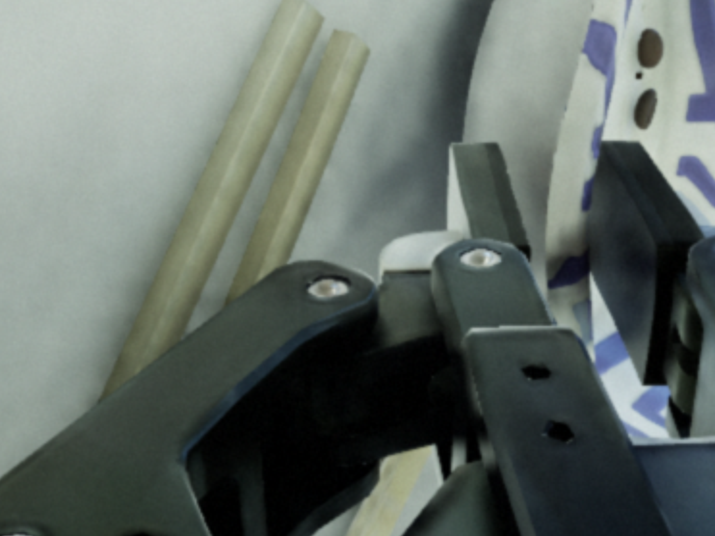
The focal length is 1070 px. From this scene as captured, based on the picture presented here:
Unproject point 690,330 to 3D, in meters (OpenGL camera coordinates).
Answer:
(0.040, -0.008, -0.129)

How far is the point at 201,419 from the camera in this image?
0.326 feet

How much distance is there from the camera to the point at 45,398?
13.0 centimetres

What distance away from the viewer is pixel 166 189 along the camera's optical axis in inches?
5.41

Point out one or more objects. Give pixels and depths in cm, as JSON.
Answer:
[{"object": "wooden stick", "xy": [199, 236], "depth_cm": 13.8}, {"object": "wooden chopstick", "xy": [340, 83], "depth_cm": 15.4}]

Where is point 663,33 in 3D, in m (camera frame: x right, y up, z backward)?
(0.075, 0.057, -0.257)

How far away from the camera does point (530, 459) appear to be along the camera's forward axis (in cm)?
8.7

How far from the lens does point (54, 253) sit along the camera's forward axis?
125 millimetres

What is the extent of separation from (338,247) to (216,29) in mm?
48

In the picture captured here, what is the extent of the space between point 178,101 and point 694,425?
74 millimetres

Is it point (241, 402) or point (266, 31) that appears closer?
point (241, 402)

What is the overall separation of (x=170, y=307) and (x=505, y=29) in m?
0.078

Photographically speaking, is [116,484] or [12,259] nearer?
[116,484]

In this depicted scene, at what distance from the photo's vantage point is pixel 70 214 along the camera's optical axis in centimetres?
12.5

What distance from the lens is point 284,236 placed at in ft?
0.500

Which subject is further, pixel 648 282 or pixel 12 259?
pixel 648 282

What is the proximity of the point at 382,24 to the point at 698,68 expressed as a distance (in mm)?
124

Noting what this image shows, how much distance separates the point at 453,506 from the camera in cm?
9.4
